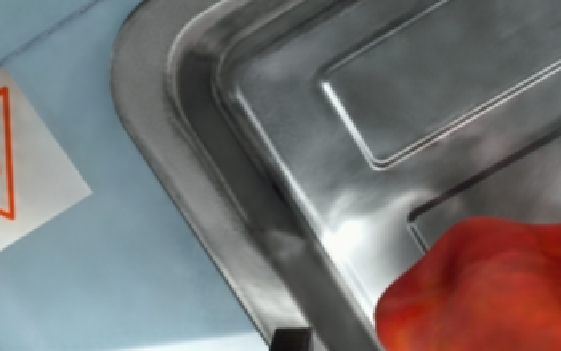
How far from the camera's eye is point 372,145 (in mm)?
175

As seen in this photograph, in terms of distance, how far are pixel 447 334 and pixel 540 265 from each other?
0.067ft

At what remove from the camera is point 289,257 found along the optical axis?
176 mm

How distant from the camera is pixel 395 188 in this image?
0.177 m

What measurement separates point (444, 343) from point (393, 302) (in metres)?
0.019

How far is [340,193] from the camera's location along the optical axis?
17.9 cm

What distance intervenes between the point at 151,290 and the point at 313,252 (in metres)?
0.035

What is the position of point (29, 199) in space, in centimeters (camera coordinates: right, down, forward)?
(-5.1, 0.5, 17.8)

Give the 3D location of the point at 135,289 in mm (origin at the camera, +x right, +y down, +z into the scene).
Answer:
(-30, 24, 179)

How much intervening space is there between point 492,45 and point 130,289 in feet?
0.297

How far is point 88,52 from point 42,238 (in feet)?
0.132

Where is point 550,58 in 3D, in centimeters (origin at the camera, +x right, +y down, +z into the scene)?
(5.5, -2.4, 16.6)

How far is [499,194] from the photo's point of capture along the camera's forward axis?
0.570 feet

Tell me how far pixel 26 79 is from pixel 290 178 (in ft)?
0.186

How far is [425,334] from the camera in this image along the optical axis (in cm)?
14.9

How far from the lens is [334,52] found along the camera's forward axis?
0.172 m

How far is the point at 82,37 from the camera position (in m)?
0.169

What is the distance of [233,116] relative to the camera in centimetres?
17.8
